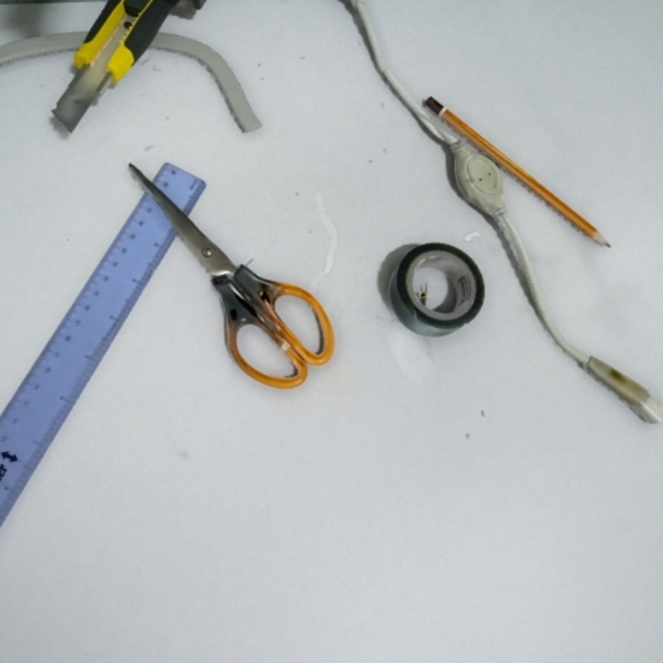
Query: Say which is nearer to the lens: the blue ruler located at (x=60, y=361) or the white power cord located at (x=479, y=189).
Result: the blue ruler
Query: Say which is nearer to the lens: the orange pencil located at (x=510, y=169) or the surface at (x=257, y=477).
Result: the surface at (x=257, y=477)
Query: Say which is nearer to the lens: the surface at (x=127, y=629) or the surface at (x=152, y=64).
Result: the surface at (x=127, y=629)
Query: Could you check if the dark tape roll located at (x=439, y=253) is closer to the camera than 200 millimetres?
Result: no
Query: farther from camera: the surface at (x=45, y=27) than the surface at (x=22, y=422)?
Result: yes
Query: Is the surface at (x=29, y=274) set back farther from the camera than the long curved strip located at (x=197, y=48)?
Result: no
